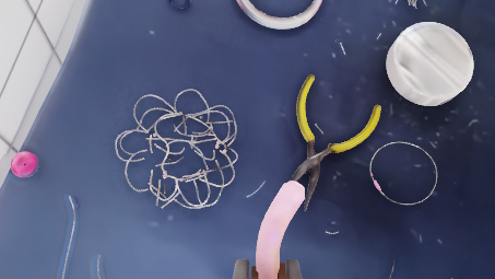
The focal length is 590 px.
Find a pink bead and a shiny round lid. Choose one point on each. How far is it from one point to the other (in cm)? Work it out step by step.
Pink bead: pixel (28, 169), depth: about 50.6 cm
Shiny round lid: pixel (425, 56), depth: about 55.1 cm
Difference across the image: about 36.9 cm
Depth difference = 55.1 - 50.6 = 4.5 cm
Distance = sqrt(difference across the image^2 + depth difference^2) = sqrt(36.9^2 + 4.5^2) = 37.2 cm
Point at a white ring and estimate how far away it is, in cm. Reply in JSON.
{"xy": [266, 19], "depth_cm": 56.6}
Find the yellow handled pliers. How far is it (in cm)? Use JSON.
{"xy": [314, 158], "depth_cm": 53.7}
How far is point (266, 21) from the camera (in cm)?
56.6
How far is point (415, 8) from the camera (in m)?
0.59
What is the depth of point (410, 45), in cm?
55.2
